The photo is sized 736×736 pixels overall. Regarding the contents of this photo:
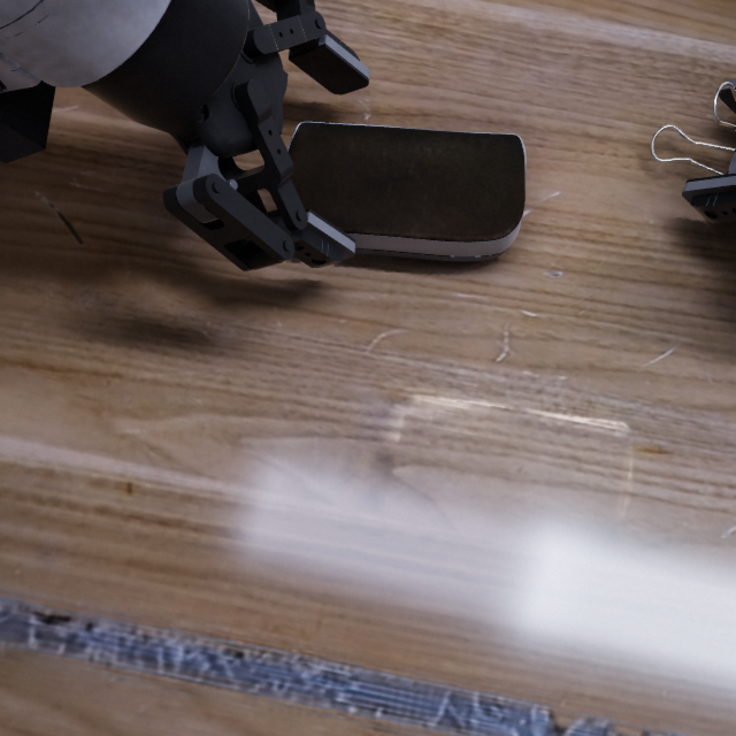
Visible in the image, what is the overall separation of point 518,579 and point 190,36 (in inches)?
10.80

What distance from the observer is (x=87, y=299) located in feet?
2.700

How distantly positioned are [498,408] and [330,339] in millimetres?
85

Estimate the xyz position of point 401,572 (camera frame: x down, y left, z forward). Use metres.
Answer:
(0.090, -0.015, 0.766)

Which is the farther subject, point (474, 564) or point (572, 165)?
point (572, 165)

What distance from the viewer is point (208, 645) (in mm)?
755

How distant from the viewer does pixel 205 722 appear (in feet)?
2.433

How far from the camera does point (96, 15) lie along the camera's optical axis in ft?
2.139

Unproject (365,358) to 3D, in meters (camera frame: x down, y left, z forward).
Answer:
(-0.005, 0.001, 0.807)

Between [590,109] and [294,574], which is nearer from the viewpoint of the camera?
[294,574]

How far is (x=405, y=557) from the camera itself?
769 mm

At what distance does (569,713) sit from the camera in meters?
0.739

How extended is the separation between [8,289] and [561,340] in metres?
0.264

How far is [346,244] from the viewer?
0.785 m

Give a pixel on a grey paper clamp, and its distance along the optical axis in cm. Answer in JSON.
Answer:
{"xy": [733, 162], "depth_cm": 82.4}

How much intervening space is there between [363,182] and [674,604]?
0.241 meters

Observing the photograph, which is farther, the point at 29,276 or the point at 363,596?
the point at 29,276

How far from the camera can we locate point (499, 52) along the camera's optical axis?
34.32 inches
